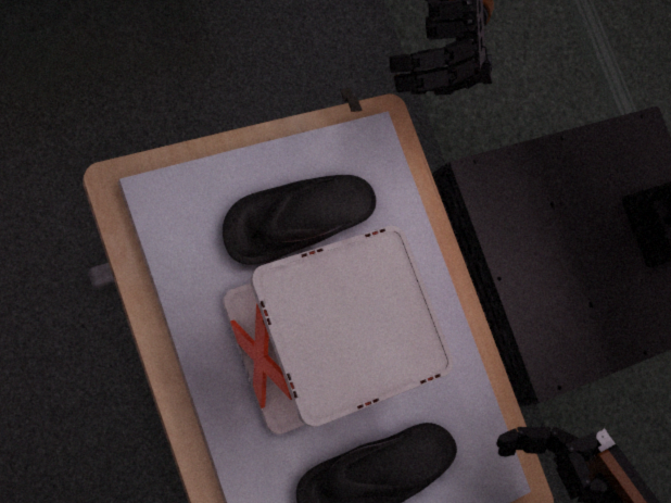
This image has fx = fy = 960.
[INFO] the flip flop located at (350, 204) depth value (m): 1.62
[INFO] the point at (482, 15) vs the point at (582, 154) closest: point at (482, 15)
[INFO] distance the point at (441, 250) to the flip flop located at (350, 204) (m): 0.20
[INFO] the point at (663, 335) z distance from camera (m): 2.11
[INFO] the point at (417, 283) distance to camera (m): 1.46
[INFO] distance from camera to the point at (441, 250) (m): 1.71
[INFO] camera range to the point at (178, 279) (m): 1.50
